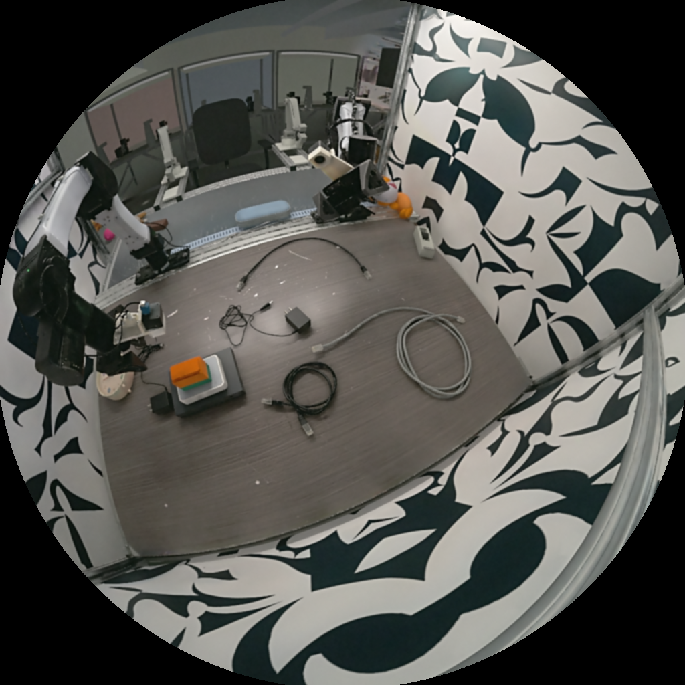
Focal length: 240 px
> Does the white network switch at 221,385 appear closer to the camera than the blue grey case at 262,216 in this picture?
Yes.
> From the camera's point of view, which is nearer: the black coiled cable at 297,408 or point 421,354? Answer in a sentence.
For the black coiled cable at 297,408 versus point 421,354, closer to the camera is the black coiled cable at 297,408.
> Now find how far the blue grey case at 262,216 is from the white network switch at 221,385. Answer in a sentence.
The straight-line distance between the white network switch at 221,385 and the blue grey case at 262,216 is 54.3 cm.
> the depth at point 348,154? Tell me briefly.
The image puts point 348,154 at a depth of 39.5 cm.
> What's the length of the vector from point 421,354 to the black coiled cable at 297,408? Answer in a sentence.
In the real scene, point 421,354 and the black coiled cable at 297,408 are separated by 29.5 cm, point to point.
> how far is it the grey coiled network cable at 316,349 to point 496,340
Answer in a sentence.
A string stretched from the grey coiled network cable at 316,349 to point 496,340 would measure 48.6 cm.
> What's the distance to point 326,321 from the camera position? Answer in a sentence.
By my estimate, point 326,321 is 54.1 cm from the camera.
